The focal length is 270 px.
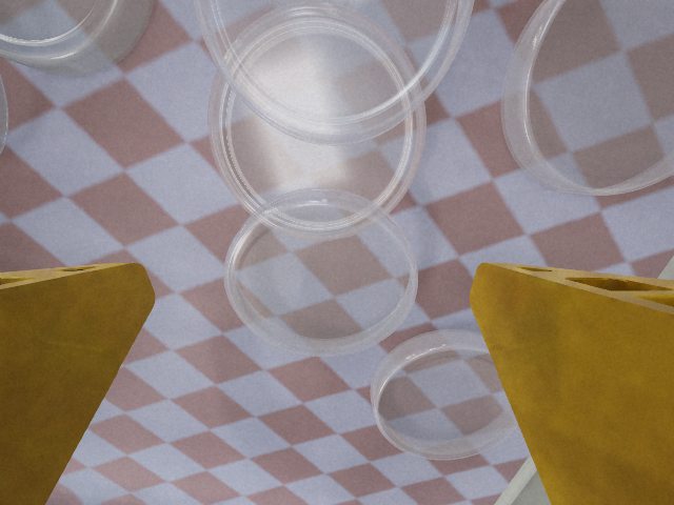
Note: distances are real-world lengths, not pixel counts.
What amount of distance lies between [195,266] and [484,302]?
0.13 m

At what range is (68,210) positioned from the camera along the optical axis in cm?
12.6

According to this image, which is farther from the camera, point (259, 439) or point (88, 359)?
point (259, 439)

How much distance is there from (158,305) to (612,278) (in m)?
0.18

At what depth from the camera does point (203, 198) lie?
4.85 inches

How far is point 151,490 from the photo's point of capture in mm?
193

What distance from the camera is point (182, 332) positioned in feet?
0.48

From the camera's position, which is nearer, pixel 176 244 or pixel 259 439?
pixel 176 244

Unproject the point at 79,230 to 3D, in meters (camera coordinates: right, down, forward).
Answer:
(-0.125, -0.010, 0.129)

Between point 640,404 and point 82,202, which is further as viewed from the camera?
point 82,202

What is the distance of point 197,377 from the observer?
15.8 cm

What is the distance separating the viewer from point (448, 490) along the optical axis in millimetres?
188

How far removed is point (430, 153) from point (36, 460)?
0.471 feet

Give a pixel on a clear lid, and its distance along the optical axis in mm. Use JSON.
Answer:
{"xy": [291, 293], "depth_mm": 117}

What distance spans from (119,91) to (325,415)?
7.71 inches

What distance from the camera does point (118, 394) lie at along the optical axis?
16.3 cm

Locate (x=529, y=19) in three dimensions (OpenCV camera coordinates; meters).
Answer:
(0.072, -0.087, 0.100)

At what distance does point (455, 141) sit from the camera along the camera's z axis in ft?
0.37
